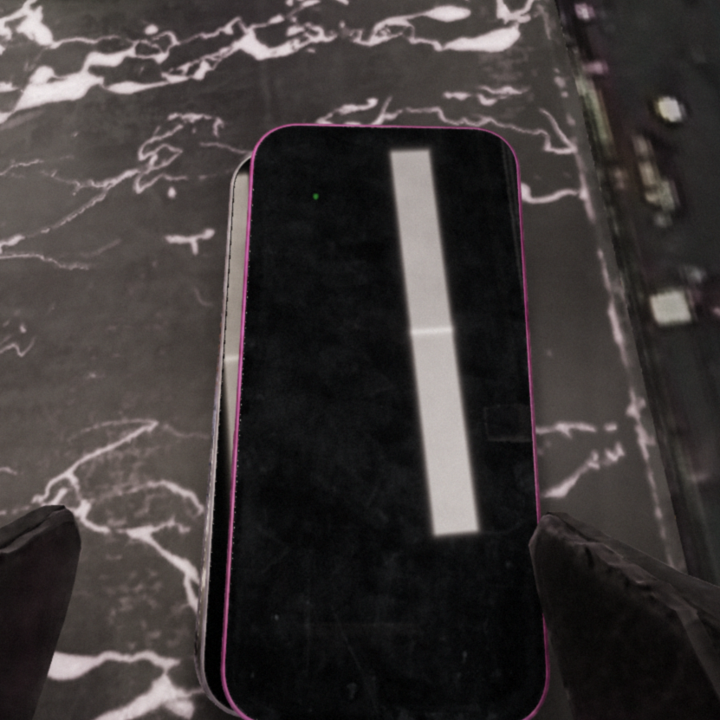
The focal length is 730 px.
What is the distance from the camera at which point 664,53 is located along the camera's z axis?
0.264 m

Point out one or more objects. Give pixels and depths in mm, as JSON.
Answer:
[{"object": "phone", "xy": [372, 558], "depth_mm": 164}]

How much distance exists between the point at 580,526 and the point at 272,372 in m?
0.079

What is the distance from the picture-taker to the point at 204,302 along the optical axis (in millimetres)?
235

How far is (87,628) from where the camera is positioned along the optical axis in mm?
203

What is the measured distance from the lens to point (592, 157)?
24.6cm

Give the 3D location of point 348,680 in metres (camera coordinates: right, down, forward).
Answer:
(-0.002, 0.068, 0.157)

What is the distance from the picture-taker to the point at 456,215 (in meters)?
0.188

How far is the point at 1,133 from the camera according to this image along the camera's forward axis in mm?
261

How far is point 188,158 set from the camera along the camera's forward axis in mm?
254

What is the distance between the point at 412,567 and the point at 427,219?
0.086 m

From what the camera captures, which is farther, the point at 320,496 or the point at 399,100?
the point at 399,100

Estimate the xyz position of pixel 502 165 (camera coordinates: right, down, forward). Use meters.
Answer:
(0.037, -0.051, 0.193)

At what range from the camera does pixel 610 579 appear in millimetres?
112

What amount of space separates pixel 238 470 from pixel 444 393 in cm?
5.1

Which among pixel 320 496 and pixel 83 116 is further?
pixel 83 116

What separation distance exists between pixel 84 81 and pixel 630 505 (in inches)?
9.26

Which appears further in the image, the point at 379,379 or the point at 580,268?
the point at 580,268
